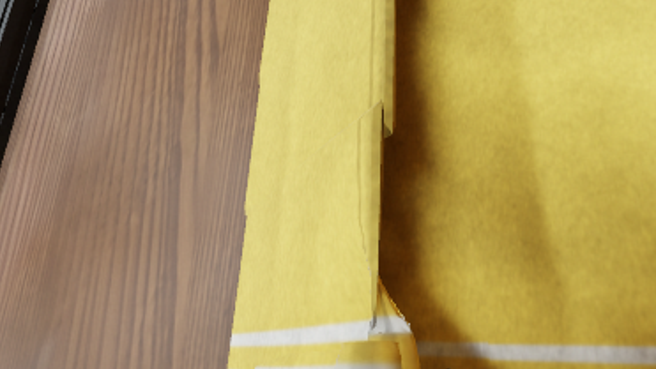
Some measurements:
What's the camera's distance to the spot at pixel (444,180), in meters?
Approx. 0.126 m
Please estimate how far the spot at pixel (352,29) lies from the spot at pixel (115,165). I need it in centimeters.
Approx. 17.4 cm
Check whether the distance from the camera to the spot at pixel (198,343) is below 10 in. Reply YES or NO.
YES
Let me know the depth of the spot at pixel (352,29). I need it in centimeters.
Approx. 12.5 cm
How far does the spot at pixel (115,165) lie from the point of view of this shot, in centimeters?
Approx. 24.7 cm
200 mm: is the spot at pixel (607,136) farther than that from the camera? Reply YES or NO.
NO
